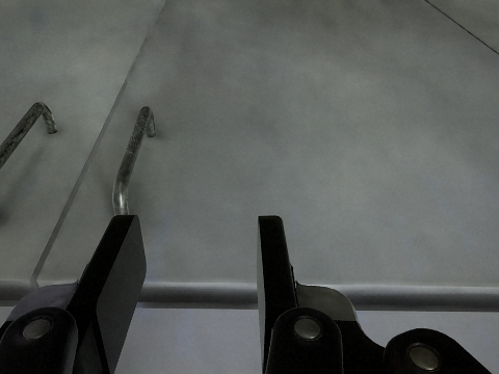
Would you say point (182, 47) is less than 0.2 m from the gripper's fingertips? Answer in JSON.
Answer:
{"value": false}
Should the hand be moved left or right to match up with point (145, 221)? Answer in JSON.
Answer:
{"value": "left"}
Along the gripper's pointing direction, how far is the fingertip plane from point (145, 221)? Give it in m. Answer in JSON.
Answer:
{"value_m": 0.107}
